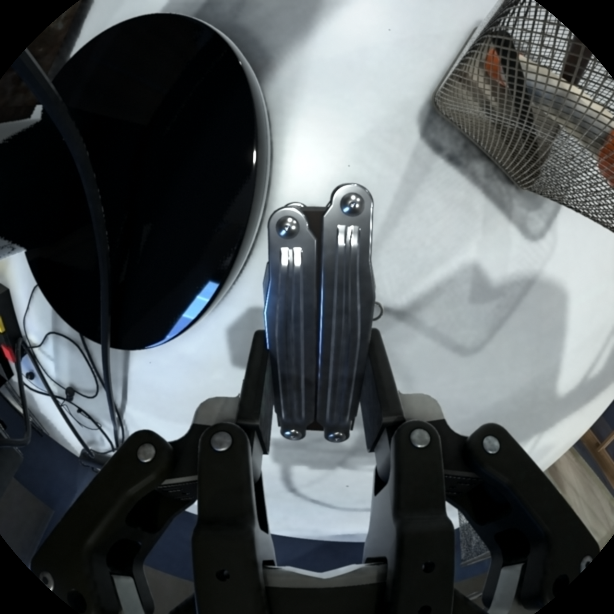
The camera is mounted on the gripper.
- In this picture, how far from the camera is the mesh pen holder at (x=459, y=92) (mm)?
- The camera is 79 mm from the mesh pen holder at (x=459, y=92).
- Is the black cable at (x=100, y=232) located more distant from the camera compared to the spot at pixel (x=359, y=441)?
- Nope
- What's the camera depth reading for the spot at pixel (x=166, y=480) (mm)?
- Approximately 46 mm.
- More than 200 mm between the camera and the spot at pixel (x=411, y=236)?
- Nope
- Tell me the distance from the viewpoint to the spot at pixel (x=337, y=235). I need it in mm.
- Roughly 62 mm from the viewpoint.
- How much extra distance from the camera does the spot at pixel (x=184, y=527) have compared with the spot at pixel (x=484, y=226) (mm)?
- That's about 213 mm.
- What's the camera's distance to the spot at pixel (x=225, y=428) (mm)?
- Somewhere near 55 mm.
